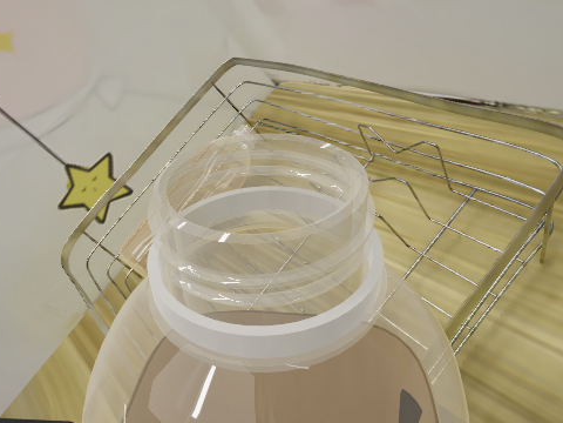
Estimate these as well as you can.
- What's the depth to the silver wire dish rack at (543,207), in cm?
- 26.3 cm
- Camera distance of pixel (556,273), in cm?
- 35.0 cm
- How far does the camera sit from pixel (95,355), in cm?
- 52.0 cm
